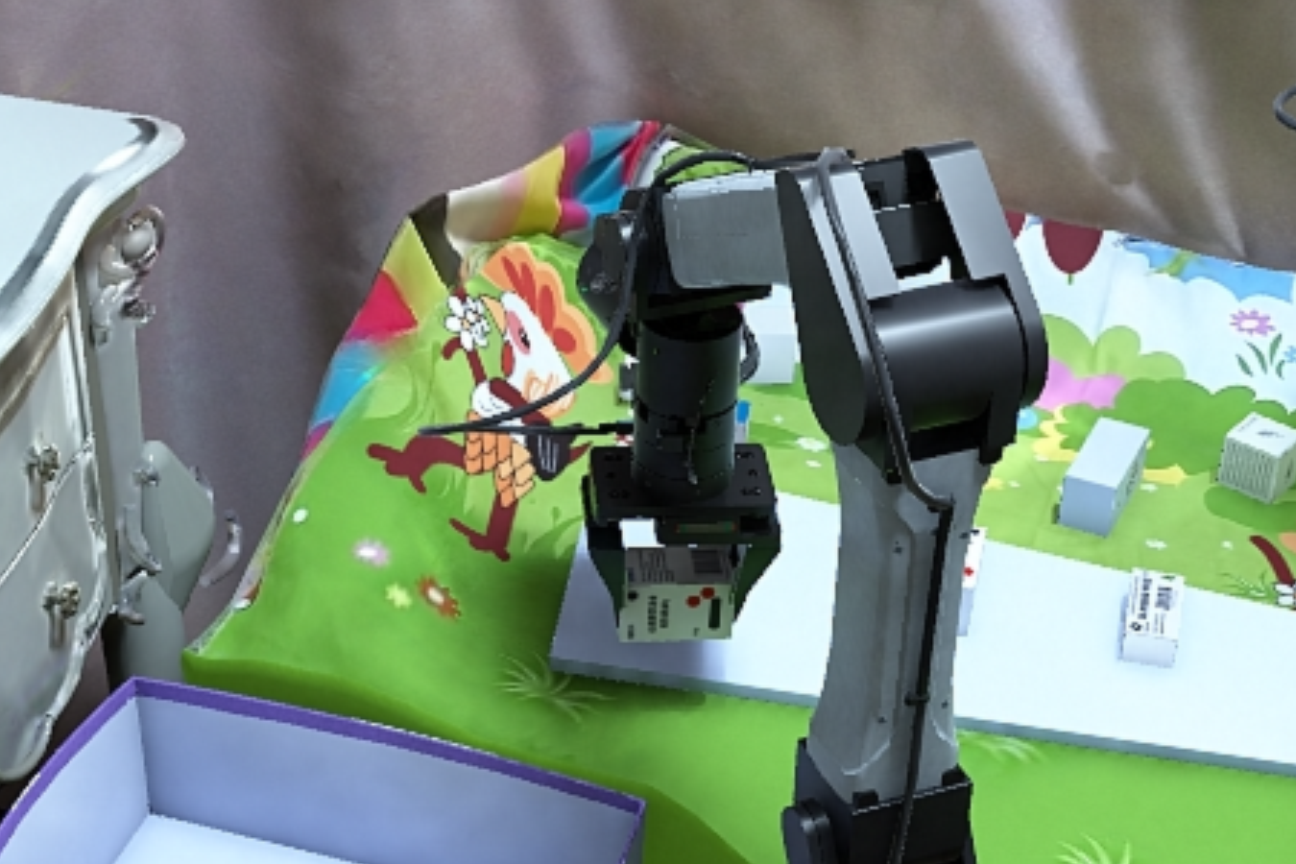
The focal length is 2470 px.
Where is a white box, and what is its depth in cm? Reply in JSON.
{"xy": [692, 580], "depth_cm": 143.3}
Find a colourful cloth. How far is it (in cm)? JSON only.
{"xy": [540, 217], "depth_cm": 181.4}
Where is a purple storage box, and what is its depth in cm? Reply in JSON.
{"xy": [263, 839], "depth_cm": 155.2}
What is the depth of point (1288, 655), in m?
1.524
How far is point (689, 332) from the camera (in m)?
1.330
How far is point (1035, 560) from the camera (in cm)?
160.2
